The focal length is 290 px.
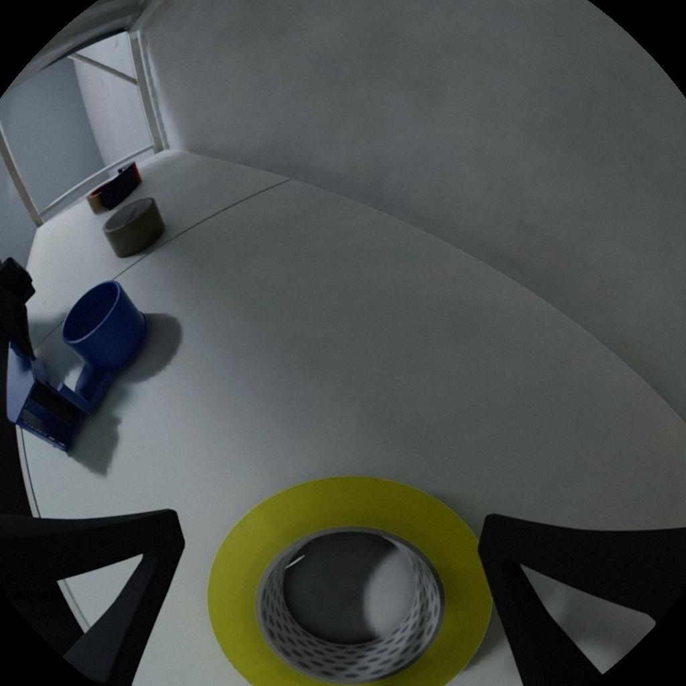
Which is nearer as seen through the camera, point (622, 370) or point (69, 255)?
point (622, 370)

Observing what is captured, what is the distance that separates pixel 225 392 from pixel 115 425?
0.103 meters

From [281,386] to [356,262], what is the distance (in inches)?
5.76

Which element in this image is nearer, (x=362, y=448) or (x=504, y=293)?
(x=362, y=448)

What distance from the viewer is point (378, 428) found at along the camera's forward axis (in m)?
0.181

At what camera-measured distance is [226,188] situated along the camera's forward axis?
407mm

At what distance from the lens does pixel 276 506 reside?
112 mm

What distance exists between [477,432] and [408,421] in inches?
1.95

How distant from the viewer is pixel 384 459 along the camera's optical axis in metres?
0.169

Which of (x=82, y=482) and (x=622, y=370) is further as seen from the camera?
(x=622, y=370)

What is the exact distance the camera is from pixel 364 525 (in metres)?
0.107

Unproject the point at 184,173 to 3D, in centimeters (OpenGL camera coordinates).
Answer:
(-34.5, 36.9, -49.1)

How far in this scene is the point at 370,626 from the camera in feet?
0.351

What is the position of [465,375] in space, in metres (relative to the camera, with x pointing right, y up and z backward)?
(0.091, -0.024, -0.203)

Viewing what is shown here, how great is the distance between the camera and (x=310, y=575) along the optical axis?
12.7 cm

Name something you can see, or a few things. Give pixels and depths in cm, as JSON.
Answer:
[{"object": "blue tape dispenser", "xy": [38, 406], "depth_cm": 15.7}, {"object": "yellow tape roll", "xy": [277, 639], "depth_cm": 7.8}]

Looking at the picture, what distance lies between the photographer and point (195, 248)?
0.999 feet

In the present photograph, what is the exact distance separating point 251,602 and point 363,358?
0.171 m
